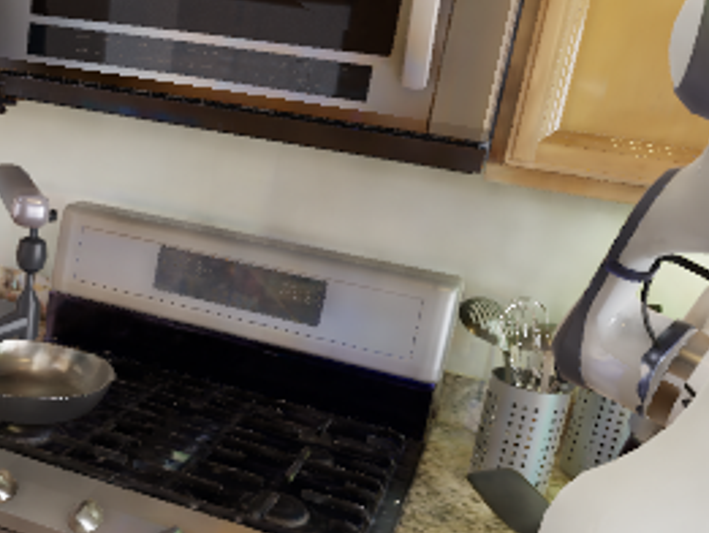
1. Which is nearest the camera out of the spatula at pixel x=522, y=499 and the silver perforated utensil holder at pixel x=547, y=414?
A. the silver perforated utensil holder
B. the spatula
B
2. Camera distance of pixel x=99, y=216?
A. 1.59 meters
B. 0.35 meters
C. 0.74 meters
A
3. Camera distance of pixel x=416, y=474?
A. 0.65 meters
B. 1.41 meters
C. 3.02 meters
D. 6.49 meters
B
